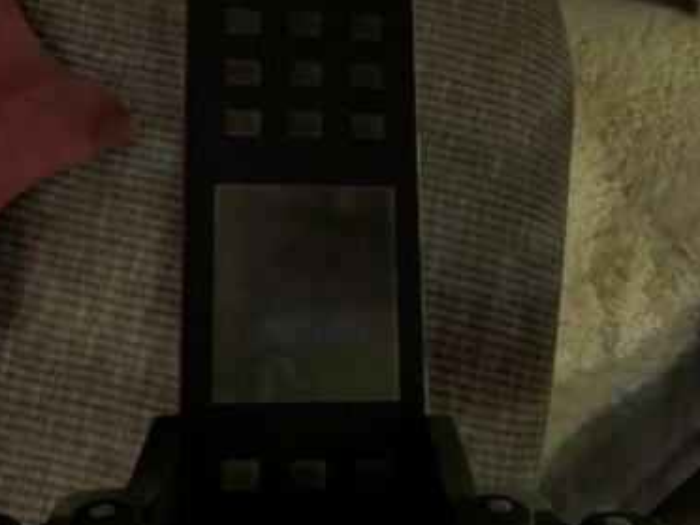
Find the distance between pixel (36, 418) and the camera.
(A) 0.387 metres (B) 0.573 metres
A
Distance, pixel (243, 251) to pixel (516, 66)?
(A) 0.100 metres (B) 0.279 metres (C) 0.059 metres (D) 0.167 metres
B
Is pixel (243, 251) further back in the scene than pixel (516, 66)?
(A) No (B) Yes
A
What distance is pixel (548, 390) from the camera at?
(A) 0.206 metres (B) 0.450 metres (C) 0.304 metres (D) 0.140 metres
B
Along the viewing direction, how far away is pixel (15, 221)?
(A) 0.859 metres (B) 0.584 metres (C) 0.269 metres (D) 0.396 metres
D
